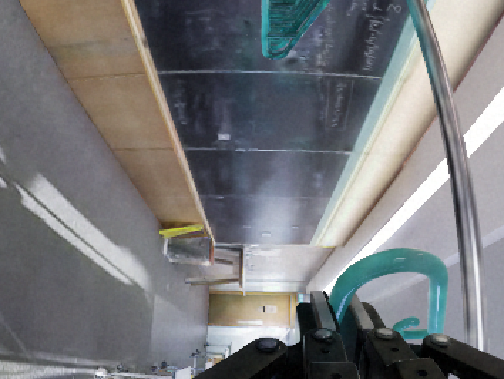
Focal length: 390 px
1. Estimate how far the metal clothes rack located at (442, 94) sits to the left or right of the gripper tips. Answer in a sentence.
The lateral shift required before the jaws line up with the metal clothes rack located at (442, 94) is 6.8 inches to the right.
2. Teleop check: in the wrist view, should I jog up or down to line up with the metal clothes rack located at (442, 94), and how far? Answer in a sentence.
The gripper-frame vertical offset from the gripper line to the metal clothes rack located at (442, 94) comes out to 5.1 inches up.
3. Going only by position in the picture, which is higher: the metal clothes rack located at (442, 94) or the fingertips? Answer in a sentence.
In the picture, the metal clothes rack located at (442, 94) appears higher than the fingertips.
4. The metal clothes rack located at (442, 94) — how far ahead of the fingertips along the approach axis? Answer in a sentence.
Along the gripper's pointing direction, the metal clothes rack located at (442, 94) lies ahead of the fingertips by 10.2 inches.
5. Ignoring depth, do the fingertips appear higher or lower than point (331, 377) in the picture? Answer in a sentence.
In the picture, the fingertips appear higher than point (331, 377).
